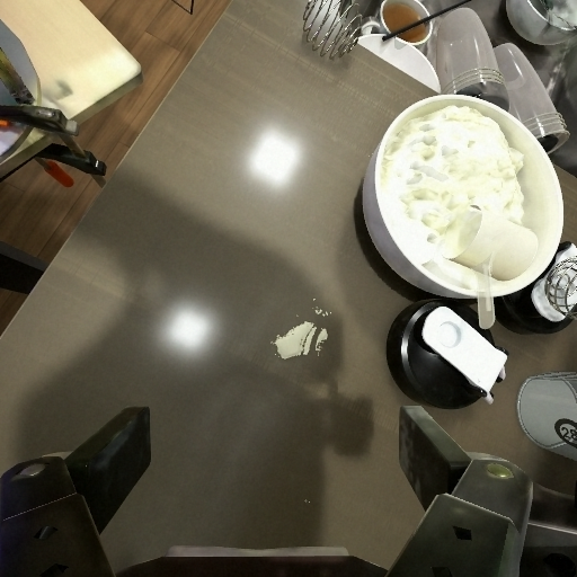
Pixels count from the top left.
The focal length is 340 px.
Of the white bowl at pixel <546, 180> and the translucent scoop at pixel <494, 246>, is the latter farther from the camera?
Answer: no
Where along the depth axis is the surface at <326, 508>, counting from the camera? Report lengths in metres.
Answer: roughly 0.271 metres
At what distance from the camera does the silver wire ball at pixel <546, 286> appear? Report lengths in metres.
Answer: roughly 0.278 metres
Find the distance between the surface at <239, 445> and the silver wire ball at pixel <546, 286>. Report lengths in metres.
Answer: roughly 0.279 metres
Please compute the straight-line distance between the translucent scoop at pixel <494, 246> and the black shaker lid at pixel <458, 376>. Report lengths in metres.
Answer: roughly 0.105 metres
